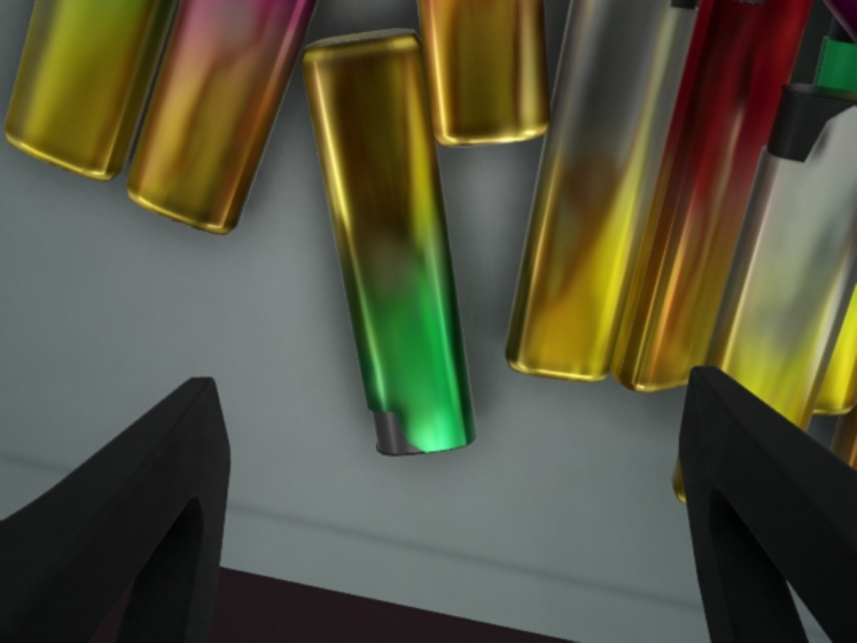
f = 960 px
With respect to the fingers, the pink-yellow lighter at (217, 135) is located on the left.
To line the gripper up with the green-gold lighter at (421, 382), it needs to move 0.2 inches to the left.
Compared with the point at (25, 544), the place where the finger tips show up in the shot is higher.
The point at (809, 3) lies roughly 3.6 inches from the fingertips.
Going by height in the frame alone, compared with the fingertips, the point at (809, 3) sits higher.
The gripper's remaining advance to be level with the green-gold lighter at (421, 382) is 2.0 inches.
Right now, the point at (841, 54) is 3.7 inches from the gripper tips.
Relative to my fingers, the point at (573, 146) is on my right.
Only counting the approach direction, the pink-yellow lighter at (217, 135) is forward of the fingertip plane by 2.4 inches.
